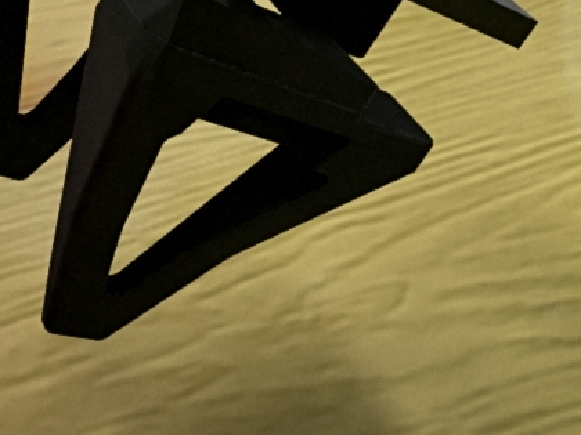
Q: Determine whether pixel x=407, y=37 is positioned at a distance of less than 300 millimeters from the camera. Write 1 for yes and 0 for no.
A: 0
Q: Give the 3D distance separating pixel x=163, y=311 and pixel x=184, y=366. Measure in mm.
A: Approximately 24 millimeters.
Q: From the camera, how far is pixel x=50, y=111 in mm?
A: Approximately 257 millimeters.
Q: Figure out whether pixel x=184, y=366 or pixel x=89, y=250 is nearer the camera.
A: Pixel x=89, y=250.
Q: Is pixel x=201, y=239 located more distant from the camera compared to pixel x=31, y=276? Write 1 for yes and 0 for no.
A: 0
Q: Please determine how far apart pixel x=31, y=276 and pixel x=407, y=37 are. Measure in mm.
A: Approximately 217 millimeters.
